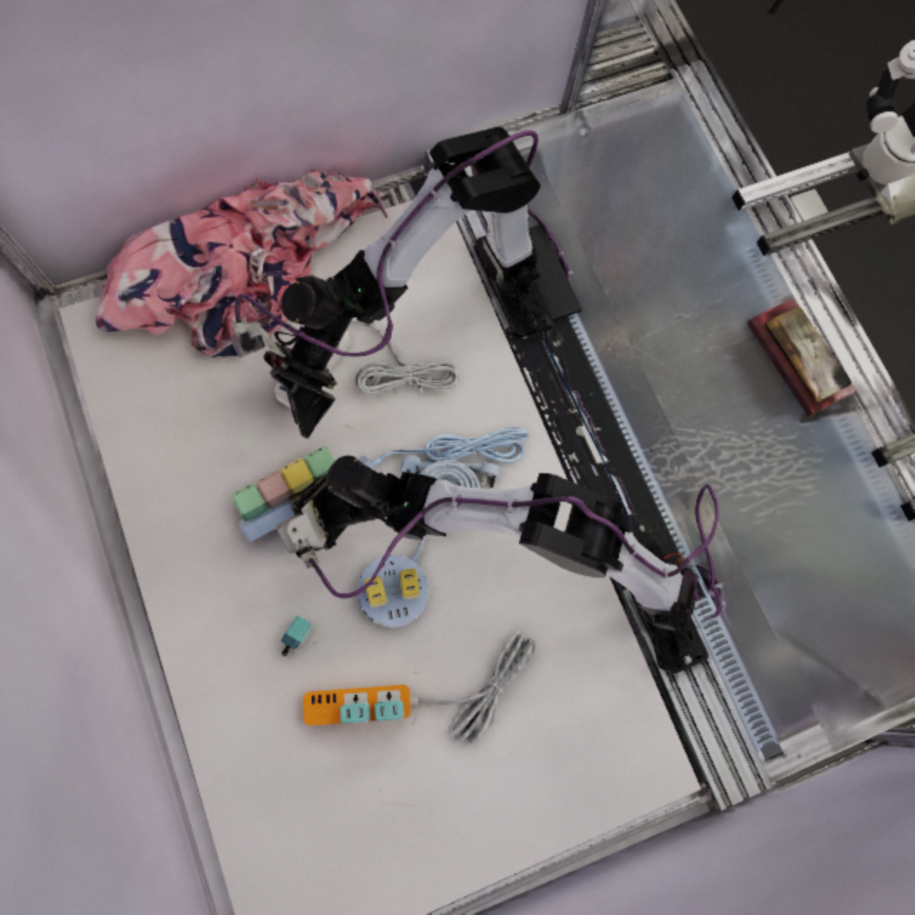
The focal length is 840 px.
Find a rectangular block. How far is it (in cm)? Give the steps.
Position in the image: (795, 343)
Endpoints: (781, 314), (834, 393)
Span in pixels = sqrt((834 - 781)^2 + (393 - 314)^2) = 95 px
True span: about 16.3 cm
Depth = focal length * true span / span in pixels = 840 * 16.3 / 95 = 144.1 cm
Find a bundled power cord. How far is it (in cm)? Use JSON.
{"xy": [512, 436], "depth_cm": 140.5}
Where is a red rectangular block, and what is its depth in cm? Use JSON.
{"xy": [758, 329], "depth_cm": 147.3}
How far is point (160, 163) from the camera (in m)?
1.326
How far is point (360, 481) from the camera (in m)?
1.123
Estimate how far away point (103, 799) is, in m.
0.991
